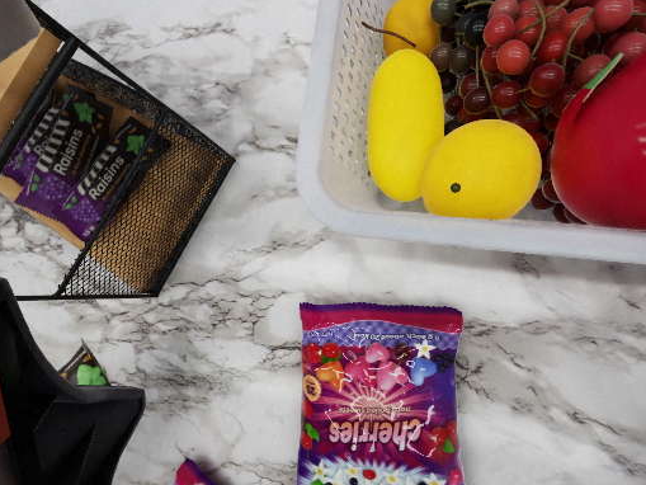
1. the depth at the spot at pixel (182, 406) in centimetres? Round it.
around 30 centimeters
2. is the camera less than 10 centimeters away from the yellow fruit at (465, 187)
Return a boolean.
false
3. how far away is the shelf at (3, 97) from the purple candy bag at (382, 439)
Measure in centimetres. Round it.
around 30 centimeters
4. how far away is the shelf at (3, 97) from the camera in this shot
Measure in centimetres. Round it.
around 16 centimeters
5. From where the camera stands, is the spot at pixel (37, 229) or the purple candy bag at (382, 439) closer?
the purple candy bag at (382, 439)
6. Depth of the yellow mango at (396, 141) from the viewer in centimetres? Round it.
around 20 centimeters
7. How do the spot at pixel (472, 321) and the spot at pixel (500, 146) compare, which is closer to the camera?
the spot at pixel (500, 146)
